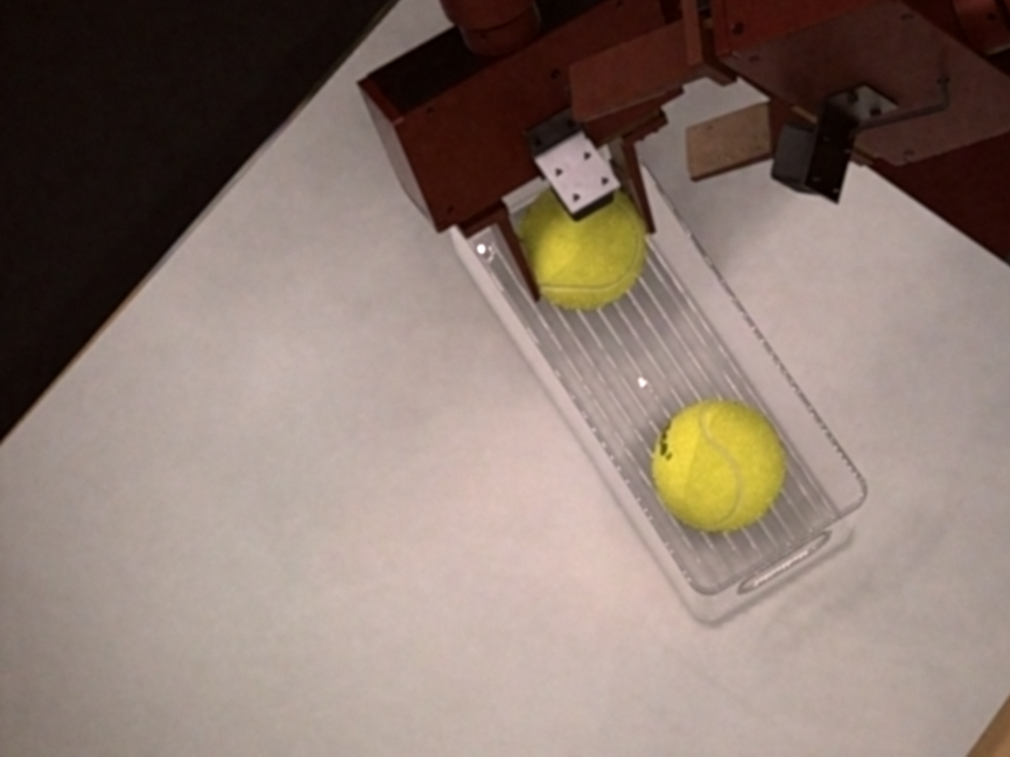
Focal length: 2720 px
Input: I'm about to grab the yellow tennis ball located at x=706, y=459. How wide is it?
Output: 0.07 m.
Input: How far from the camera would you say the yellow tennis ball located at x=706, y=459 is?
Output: 1.33 m.
